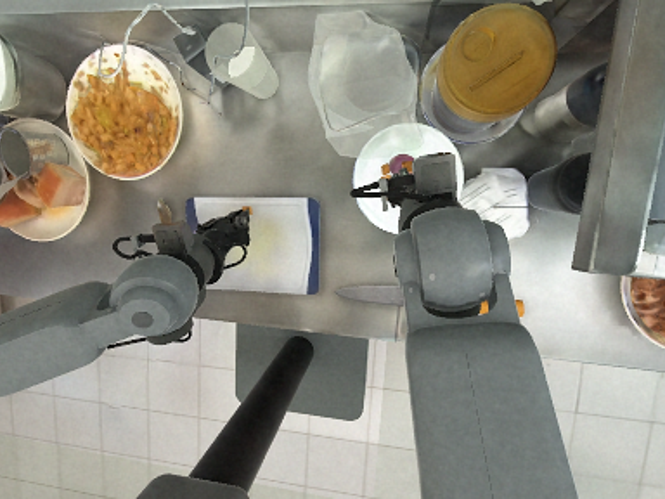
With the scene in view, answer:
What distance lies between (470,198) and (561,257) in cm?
20.8

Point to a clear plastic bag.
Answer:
(366, 113)

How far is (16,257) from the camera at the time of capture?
0.81 meters

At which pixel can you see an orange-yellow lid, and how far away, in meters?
[471,70], 0.449 meters

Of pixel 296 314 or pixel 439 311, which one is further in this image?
pixel 296 314

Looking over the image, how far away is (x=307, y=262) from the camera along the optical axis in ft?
2.26

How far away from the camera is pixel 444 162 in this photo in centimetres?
33.5

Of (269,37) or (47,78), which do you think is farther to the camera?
(47,78)

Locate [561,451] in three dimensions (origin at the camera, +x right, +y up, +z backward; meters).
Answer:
(0.146, -0.128, -0.212)

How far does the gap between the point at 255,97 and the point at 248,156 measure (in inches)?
4.60

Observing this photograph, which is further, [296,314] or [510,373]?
[296,314]

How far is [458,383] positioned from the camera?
0.775 feet

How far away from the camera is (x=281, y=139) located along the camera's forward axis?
26.58 inches

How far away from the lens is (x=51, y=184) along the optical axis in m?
0.68

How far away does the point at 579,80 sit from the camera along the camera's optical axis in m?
0.46

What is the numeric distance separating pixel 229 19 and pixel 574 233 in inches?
27.90

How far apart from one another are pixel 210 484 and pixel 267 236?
1.593ft

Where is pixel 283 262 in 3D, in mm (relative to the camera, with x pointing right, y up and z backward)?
(-102, -27, -697)

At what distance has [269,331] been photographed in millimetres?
1396
